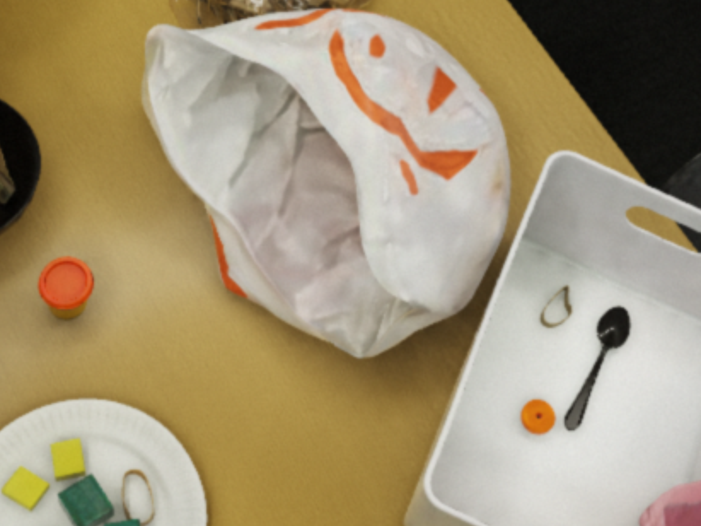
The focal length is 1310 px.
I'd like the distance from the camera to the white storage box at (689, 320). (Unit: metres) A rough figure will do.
1.4 m

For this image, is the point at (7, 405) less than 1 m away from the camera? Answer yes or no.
no

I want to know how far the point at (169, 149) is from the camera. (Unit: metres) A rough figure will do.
1.3 m

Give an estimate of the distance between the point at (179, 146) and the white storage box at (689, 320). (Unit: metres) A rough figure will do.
0.6 m

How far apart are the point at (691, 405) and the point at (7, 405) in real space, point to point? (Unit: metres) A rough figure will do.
0.7 m

